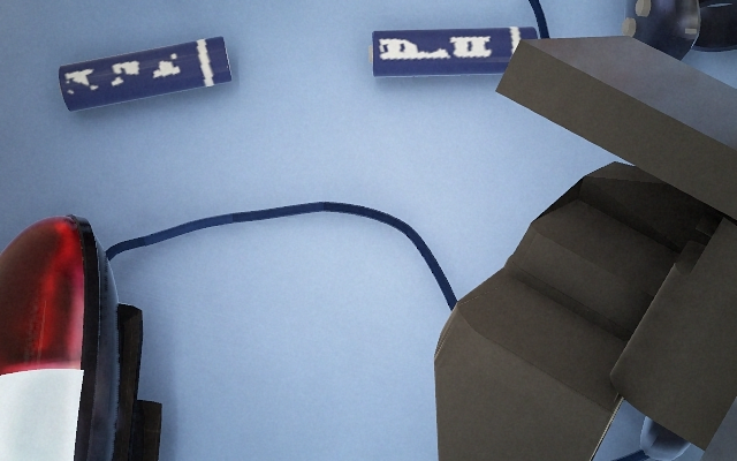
| measured depth of the cable at (261, 216) | 11.7 inches. |
| nearer of the spot at (711, 384) and the blue battery at (487, 45) | The spot at (711, 384). |
| the spot at (69, 327) camera depth | 9.4 inches. |
